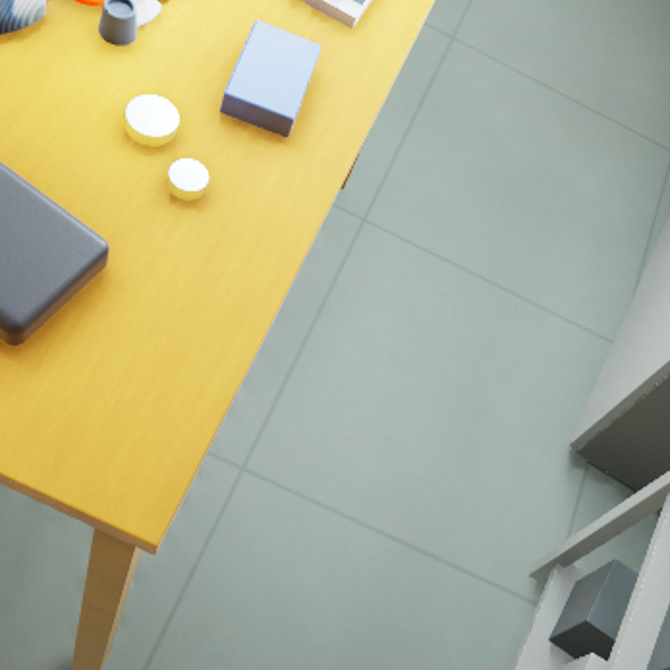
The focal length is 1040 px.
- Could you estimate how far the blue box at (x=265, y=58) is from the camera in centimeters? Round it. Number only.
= 116
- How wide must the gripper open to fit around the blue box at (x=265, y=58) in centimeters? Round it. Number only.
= 8
